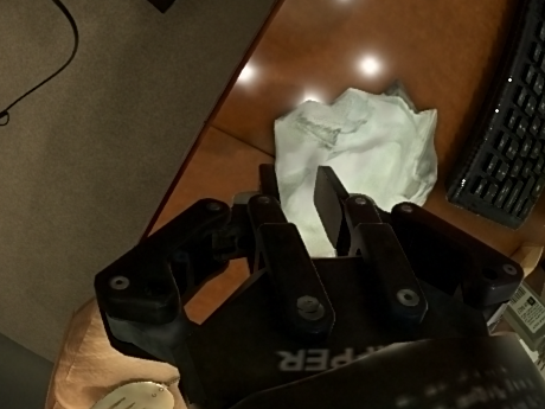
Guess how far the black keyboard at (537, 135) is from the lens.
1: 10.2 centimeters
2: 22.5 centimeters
2: 22.5 centimeters
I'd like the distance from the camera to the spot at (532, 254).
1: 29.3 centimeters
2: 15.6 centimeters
1: 29.3 centimeters
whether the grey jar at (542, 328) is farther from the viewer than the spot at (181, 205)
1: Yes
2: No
1: Yes
